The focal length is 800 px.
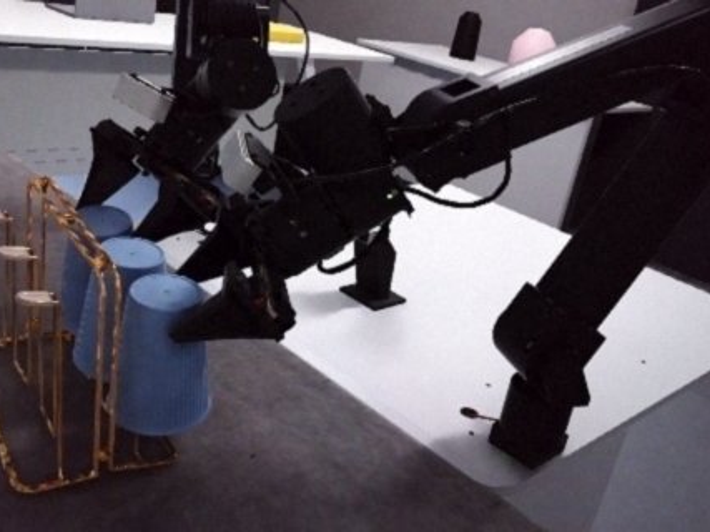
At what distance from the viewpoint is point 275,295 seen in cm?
54.9

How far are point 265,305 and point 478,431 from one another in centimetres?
31.9

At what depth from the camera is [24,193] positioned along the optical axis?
115.8cm

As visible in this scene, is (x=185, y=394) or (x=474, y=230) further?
(x=474, y=230)

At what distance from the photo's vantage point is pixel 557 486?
3.821 feet

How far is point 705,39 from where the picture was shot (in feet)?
1.998

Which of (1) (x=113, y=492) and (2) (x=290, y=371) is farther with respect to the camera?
(2) (x=290, y=371)

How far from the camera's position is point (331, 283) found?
1.045m

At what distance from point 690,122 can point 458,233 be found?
26.64 inches

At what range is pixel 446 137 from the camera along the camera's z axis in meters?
0.565

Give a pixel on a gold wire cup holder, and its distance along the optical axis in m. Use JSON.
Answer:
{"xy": [15, 251], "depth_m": 0.631}

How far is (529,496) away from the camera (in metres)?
1.102

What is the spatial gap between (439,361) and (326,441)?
0.218m

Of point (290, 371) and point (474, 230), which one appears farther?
point (474, 230)

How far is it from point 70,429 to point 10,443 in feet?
0.159

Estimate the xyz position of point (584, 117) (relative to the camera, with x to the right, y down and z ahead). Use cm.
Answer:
(17.2, -11.2, 60.5)

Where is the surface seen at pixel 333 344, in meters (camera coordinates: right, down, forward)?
(-0.024, 0.088, 0.890)

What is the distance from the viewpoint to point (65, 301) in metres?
0.748
